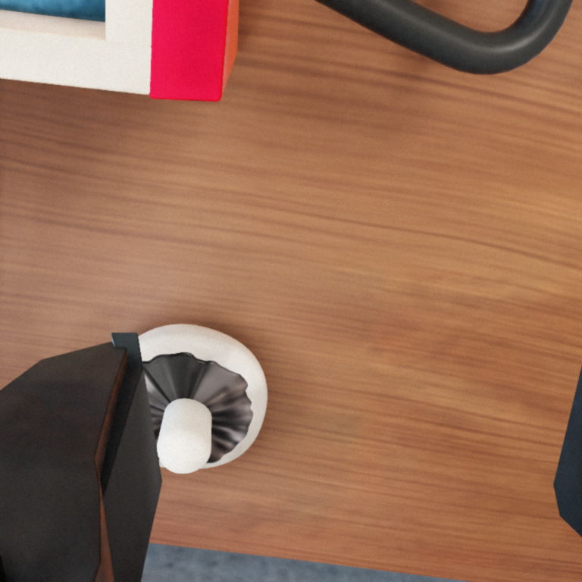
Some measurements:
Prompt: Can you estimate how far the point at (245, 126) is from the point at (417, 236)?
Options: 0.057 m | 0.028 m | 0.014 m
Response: 0.057 m

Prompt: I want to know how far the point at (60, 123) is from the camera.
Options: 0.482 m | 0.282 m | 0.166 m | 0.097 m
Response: 0.166 m

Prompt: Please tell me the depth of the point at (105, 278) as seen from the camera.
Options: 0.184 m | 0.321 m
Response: 0.184 m

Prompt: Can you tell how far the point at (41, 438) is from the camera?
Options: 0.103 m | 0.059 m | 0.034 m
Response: 0.059 m

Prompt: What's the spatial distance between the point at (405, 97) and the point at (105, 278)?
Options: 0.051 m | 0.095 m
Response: 0.095 m

